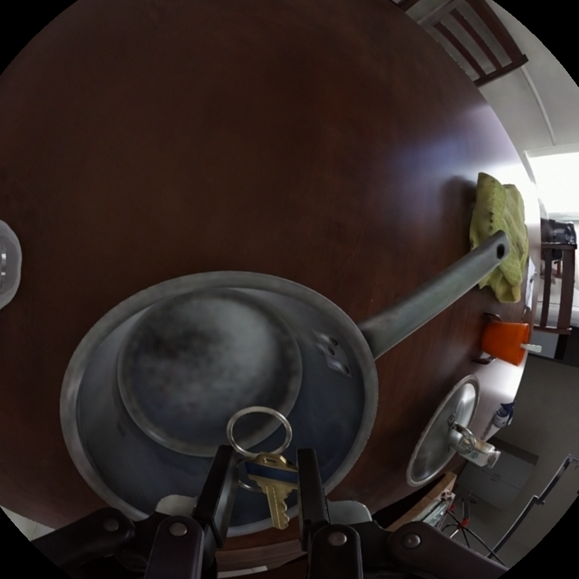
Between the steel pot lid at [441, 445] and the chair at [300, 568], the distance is 11 inches.
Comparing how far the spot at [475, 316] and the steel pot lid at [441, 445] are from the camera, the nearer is the steel pot lid at [441, 445].
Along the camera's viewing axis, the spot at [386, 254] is 9 inches out.
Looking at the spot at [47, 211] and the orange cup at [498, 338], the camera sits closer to the spot at [47, 211].
